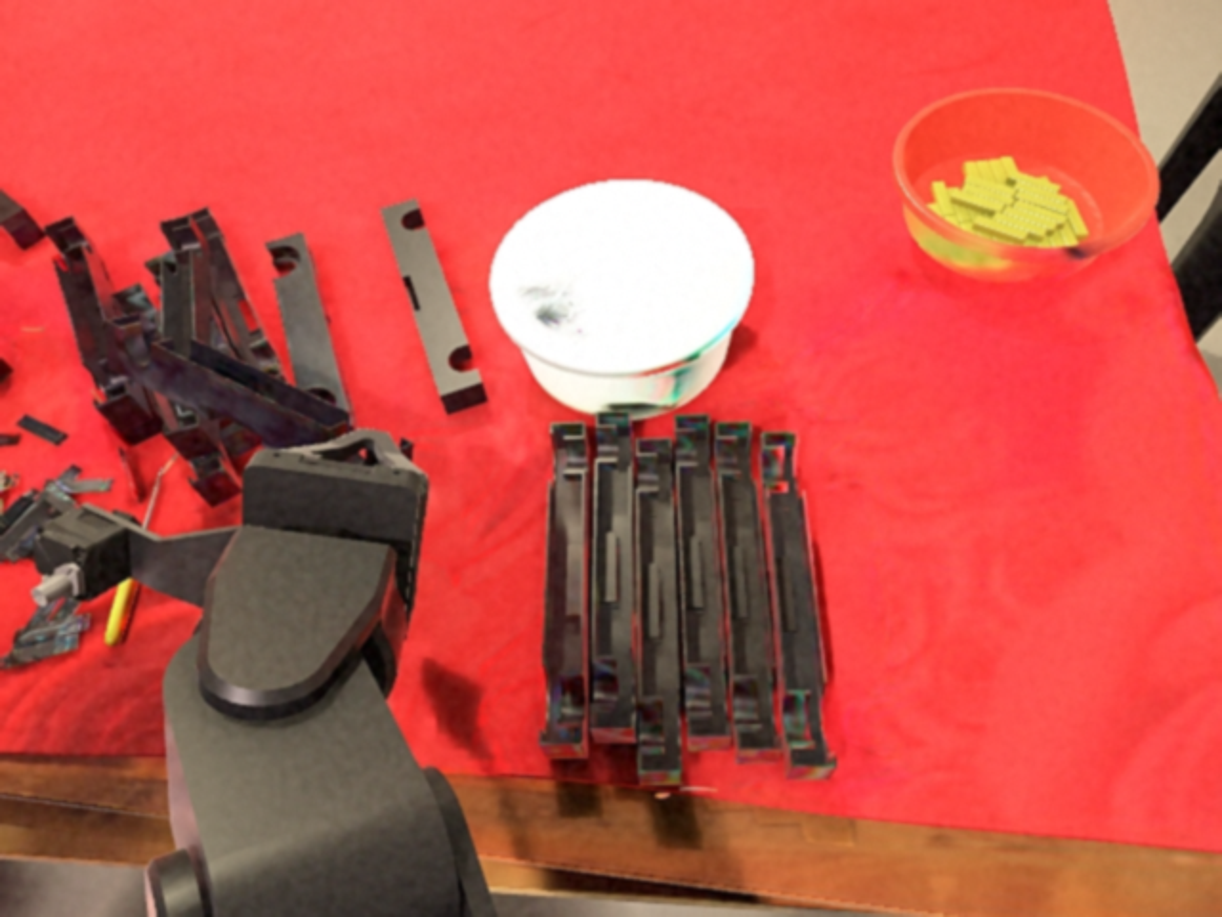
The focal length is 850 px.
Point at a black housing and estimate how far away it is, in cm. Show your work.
Position in the image: (220, 383)
Edge pixels: (207, 418), (236, 357)
Apparent span = sqrt((236 - 207)^2 + (418 - 357)^2) = 68 px
Real span: about 3.6 cm
Distance = focal length * real span / apparent span = 850 * 3.6 / 68 = 45.0 cm
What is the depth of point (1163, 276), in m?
0.58
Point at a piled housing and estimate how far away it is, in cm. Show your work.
Position in the image: (180, 304)
Edge pixels: (160, 286), (211, 286)
Apparent span = 211 - 160 = 51 px
Real span: about 3.3 cm
Distance = focal length * real span / apparent span = 850 * 3.3 / 51 = 55.0 cm
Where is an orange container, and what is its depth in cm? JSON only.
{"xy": [1093, 167], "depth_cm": 62.1}
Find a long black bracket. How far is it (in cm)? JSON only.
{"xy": [611, 667], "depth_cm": 44.5}
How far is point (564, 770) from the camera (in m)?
0.44
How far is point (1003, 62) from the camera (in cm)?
72.3
